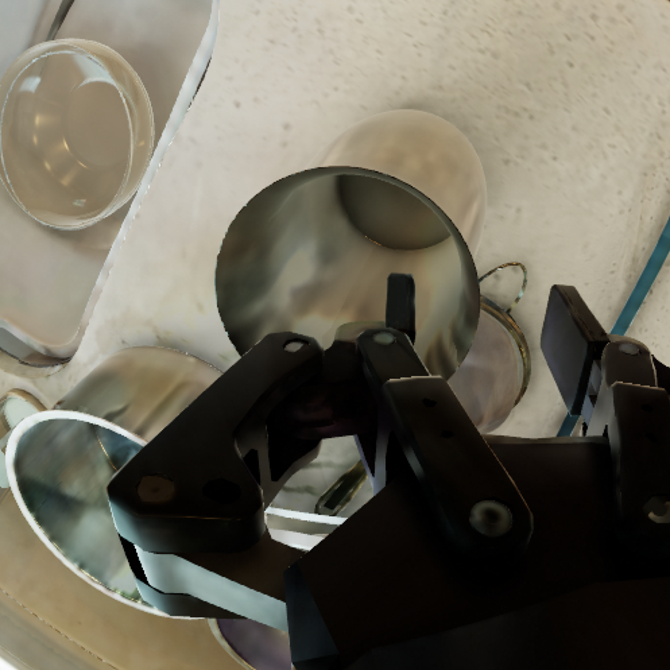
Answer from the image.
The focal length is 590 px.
[request] In the actual world, the dark cord at <657, 256> is how far from the bowl at <69, 105>? In m, please. Roughly is fine.
[reply] Roughly 0.59 m.
[request] Could you figure out which of the dark cord at <657, 256> and the spot at <150, 303> is farther away?
[reply] The spot at <150, 303> is further away.
[request] Need to know the nearer one: the spot at <566, 324> or the bowl at <69, 105>.
[reply] The spot at <566, 324> is nearer the lens.
[request] How far is the spot at <10, 28> from where the picture was taken? In m, please. Roughly is fine.
[reply] 0.51 m.
[request] What's the camera depth reading for the spot at <181, 545>? In m, please. Roughly is fine.
[reply] 0.08 m or so.
[request] Please report the distance between the lens and the spot at <259, 272>. In m, please. Roughly is fine.
[reply] It's about 0.20 m away.
[request] Give me the range from the camera to the spot at <413, 95>. In m, please. Roughly is fine.
[reply] Roughly 0.29 m.
[request] Estimate the camera's range to the spot at <221, 395>. In m, please. Roughly is fine.
[reply] Close to 0.11 m.
